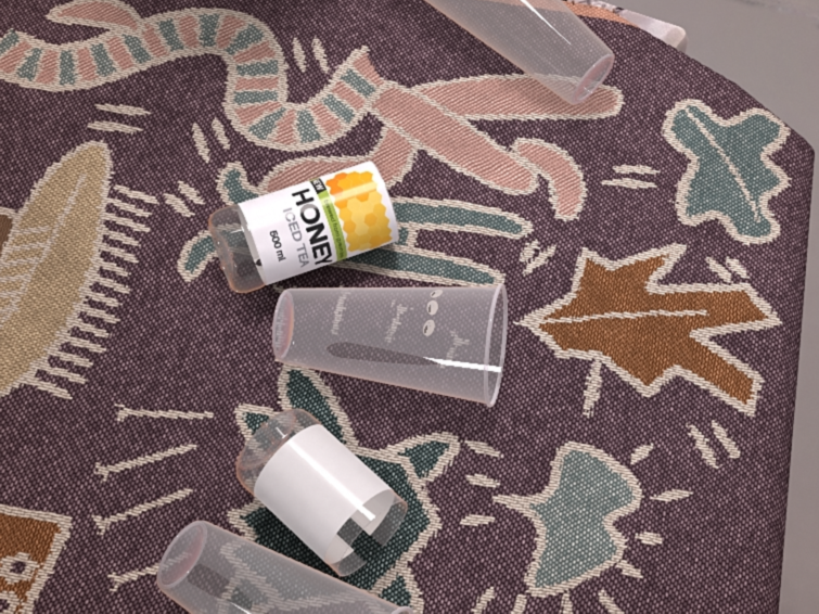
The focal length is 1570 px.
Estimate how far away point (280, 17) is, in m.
1.18
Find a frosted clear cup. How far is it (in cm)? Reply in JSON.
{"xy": [529, 24], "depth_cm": 112.1}
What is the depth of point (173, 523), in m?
0.98
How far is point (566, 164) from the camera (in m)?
1.13
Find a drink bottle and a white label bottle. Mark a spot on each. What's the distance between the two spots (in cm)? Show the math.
Drink bottle: at (297, 213), depth ≈ 102.9 cm
White label bottle: at (329, 489), depth ≈ 93.5 cm
Offset across the image ≈ 17.4 cm
Depth offset = 102.9 - 93.5 = 9.4 cm
Distance = sqrt(offset across the image^2 + depth offset^2) = sqrt(17.4^2 + 9.4^2) = 19.8 cm
